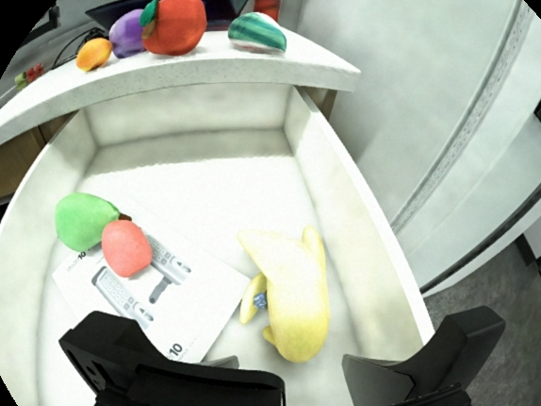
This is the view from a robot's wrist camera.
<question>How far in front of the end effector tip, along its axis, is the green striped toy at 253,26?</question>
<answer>0.11m</answer>
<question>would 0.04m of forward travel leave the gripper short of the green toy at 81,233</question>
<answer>Yes</answer>
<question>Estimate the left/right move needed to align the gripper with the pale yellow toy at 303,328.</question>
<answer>Right by 0.01m</answer>
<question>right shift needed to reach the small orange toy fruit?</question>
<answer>No</answer>
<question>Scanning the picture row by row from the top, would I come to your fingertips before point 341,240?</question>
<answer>No</answer>
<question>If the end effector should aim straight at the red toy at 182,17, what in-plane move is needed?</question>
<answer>Left by 0.10m / up by 0.28m</answer>
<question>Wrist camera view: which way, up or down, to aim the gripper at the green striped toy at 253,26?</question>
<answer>Up</answer>
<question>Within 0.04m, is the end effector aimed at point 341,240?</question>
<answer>No</answer>
